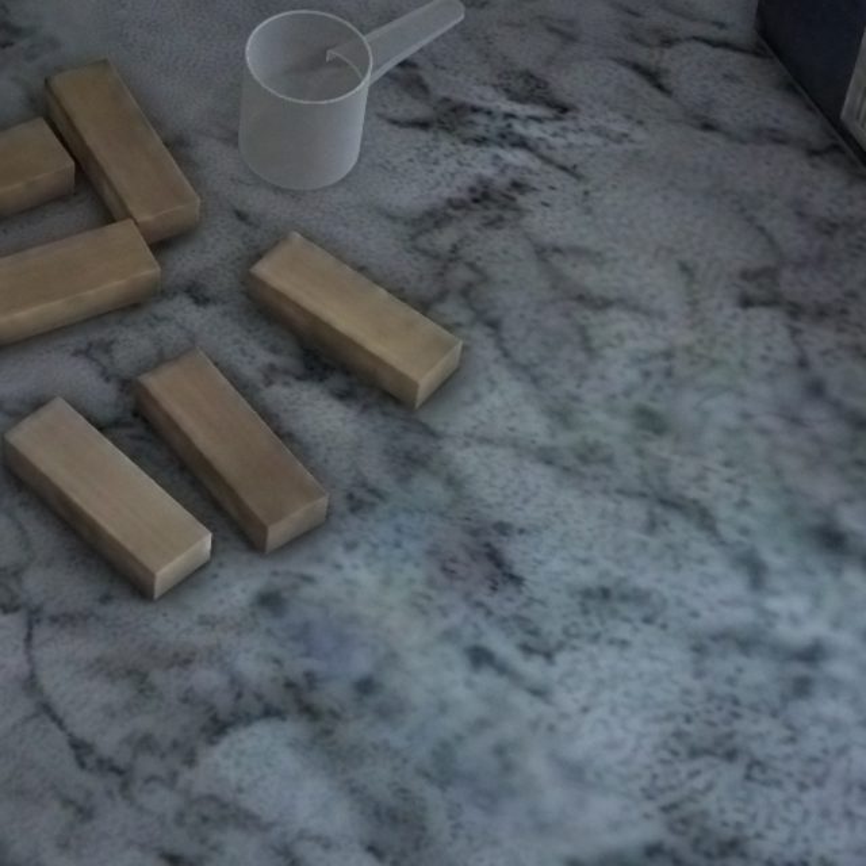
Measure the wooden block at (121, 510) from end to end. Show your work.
Physical size ≈ 7.7 cm
Edges: (21, 419), (189, 573)
Size in the image = √((189 − 21)² + (573 − 419)²) = 228 px
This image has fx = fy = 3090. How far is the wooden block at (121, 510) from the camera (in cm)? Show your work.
Depth = focal length × physical size / size in the image = 3090 × 7.7 / 228 = 104.4 cm
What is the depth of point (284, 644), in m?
0.998
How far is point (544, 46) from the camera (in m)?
1.173
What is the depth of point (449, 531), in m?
1.033
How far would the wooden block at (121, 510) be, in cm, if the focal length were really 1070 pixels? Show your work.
Depth = focal length × physical size / size in the image = 1070 × 7.7 / 228 = 36.1 cm
